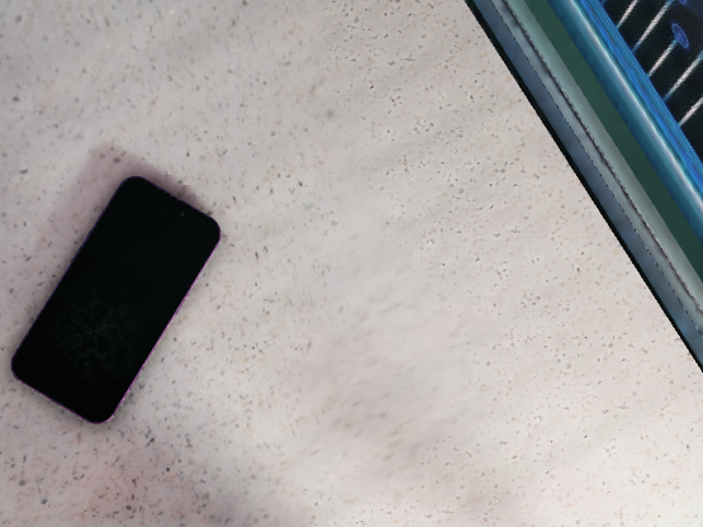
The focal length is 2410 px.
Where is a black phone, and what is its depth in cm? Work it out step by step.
Position in the image: (95, 319)
Endpoints: (53, 402), (179, 198)
Size in the image = sqrt((179 - 53)**2 + (402 - 198)**2) = 240 px
True size ~ 14.7 cm
Distance = focal length * true size / size in the image = 2410 * 14.7 / 240 = 147.6 cm
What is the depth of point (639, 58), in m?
1.517
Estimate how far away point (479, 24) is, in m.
1.515
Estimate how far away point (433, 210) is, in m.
1.492
